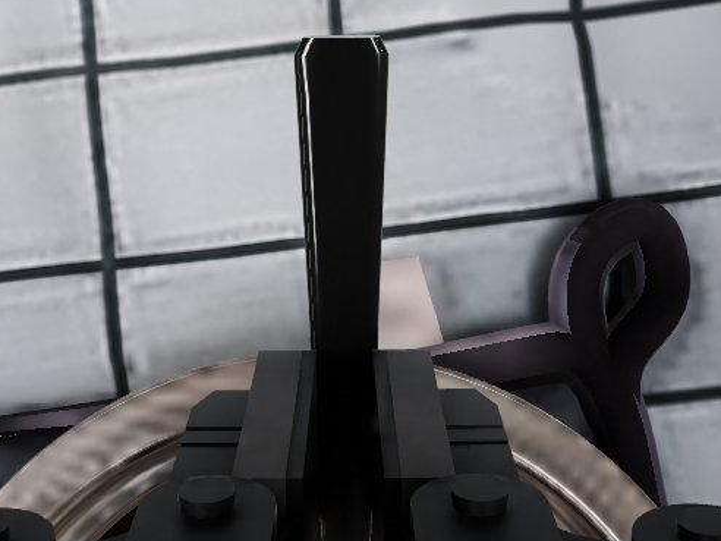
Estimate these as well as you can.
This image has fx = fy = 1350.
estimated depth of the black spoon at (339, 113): 14.7cm
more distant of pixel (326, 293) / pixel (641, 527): pixel (326, 293)
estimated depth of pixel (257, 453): 12.9cm
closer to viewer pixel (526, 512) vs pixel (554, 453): pixel (526, 512)
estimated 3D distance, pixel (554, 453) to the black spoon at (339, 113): 8.1cm
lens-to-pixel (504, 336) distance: 24.6cm
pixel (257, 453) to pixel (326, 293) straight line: 3.0cm
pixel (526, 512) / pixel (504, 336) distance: 13.2cm
